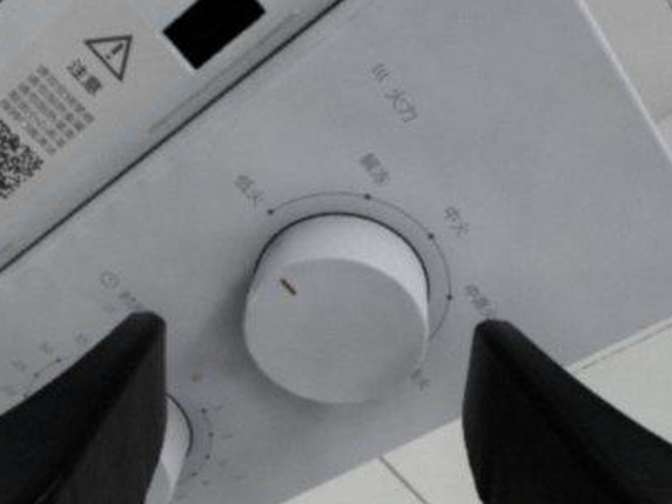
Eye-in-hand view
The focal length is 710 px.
greater camera distance (pixel (132, 40), pixel (433, 65)): Pixel (132, 40)
camera range to pixel (100, 311): 0.16 metres
nearer item, pixel (97, 220) vs pixel (252, 483): Pixel (97, 220)
estimated depth of pixel (576, 356): 0.16 metres
sensor-to-pixel (491, 222) distance: 0.14 metres
